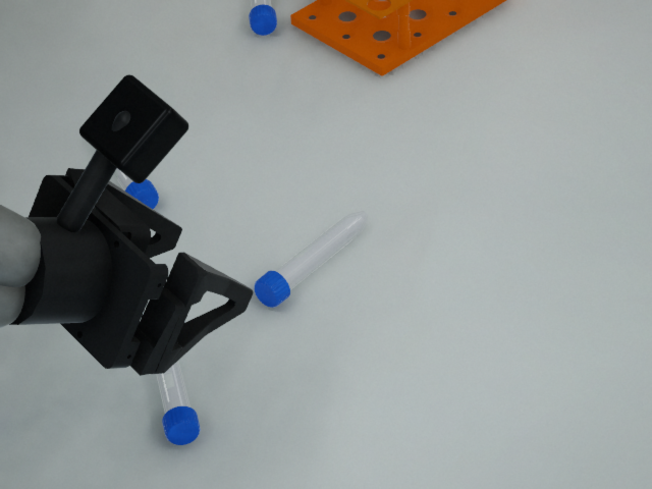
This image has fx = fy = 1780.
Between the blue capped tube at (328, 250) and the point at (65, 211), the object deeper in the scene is the blue capped tube at (328, 250).
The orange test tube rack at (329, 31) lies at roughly 135.9 cm from the camera.
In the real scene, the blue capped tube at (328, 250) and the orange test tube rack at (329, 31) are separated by 25.4 cm, point to point.
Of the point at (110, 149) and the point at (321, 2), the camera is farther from the point at (321, 2).
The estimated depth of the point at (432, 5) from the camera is 137.7 cm.
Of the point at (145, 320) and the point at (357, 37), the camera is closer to the point at (145, 320).
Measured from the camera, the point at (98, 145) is 92.1 cm away.
